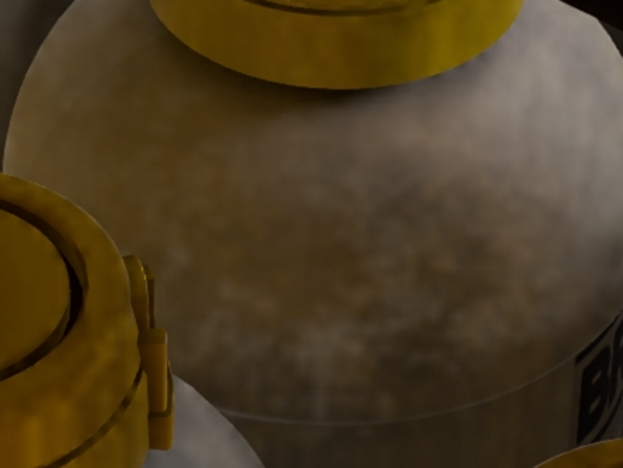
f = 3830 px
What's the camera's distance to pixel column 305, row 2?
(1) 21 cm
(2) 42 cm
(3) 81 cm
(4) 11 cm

2

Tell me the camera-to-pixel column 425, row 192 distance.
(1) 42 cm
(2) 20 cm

1

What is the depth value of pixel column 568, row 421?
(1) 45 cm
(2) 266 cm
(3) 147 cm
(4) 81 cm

1

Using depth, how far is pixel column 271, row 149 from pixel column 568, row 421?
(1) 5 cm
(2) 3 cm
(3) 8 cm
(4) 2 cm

1

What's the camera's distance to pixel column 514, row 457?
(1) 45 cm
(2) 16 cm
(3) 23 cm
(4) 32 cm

1

